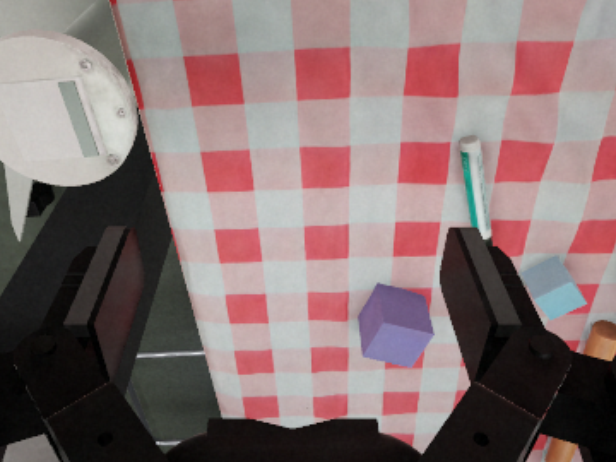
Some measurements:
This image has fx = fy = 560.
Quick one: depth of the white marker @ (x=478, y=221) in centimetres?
approx. 48.0cm

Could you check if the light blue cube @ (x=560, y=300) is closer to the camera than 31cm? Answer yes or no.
no

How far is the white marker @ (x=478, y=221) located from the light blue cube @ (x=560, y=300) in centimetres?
approx. 11.1cm

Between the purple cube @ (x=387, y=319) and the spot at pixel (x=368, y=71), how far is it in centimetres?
approx. 22.4cm

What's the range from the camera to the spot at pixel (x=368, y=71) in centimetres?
approx. 41.1cm

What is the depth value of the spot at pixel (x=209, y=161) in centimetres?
approx. 45.7cm

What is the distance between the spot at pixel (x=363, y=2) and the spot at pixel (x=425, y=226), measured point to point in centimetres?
approx. 20.9cm

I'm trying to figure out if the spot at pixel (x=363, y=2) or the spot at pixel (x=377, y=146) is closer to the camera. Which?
the spot at pixel (x=363, y=2)

